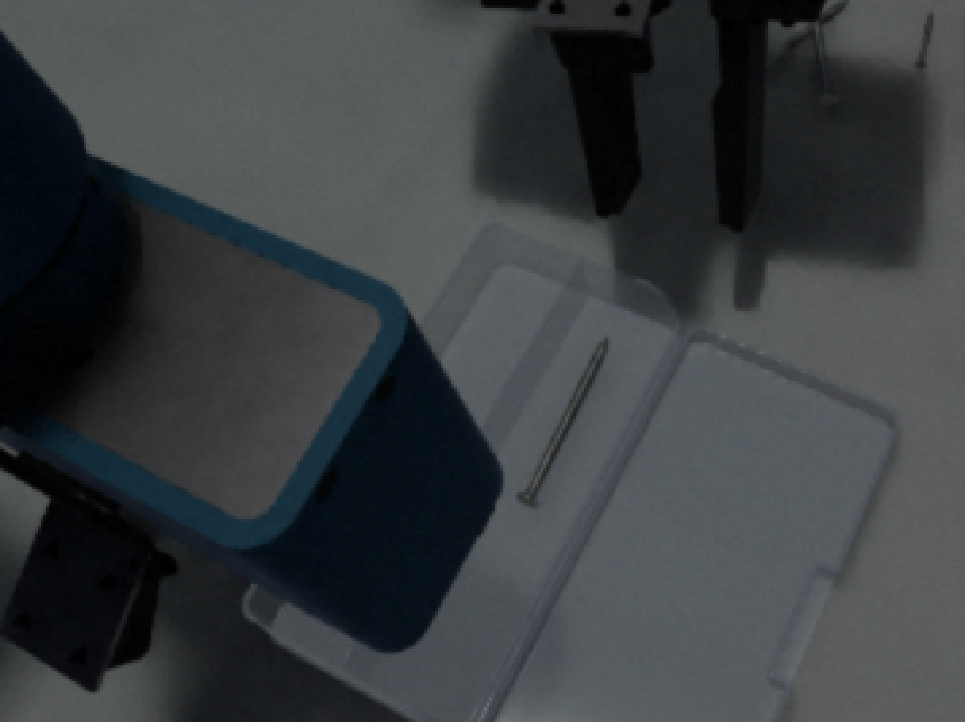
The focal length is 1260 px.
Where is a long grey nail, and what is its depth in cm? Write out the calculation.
Position in the image: (560, 431)
Endpoints: (525, 505), (597, 346)
Span in pixels = sqrt((597 - 525)^2 + (505 - 346)^2) = 175 px
True span ≈ 5.5 cm
Distance from the camera = focal length * true span / span in pixels = 1260 * 5.5 / 175 = 39.6 cm
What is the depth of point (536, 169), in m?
0.43
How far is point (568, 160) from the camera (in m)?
0.43
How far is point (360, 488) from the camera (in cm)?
20.3
